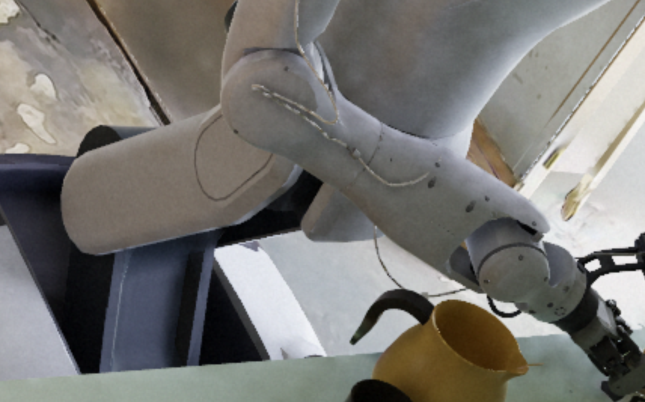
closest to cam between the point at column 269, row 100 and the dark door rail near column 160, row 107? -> point at column 269, row 100
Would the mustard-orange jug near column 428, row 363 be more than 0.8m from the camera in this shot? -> yes
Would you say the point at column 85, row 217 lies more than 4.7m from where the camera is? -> no
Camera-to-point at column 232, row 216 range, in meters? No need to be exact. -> 1.8
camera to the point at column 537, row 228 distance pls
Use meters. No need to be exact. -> 1.6
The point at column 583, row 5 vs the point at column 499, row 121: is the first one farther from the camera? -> no
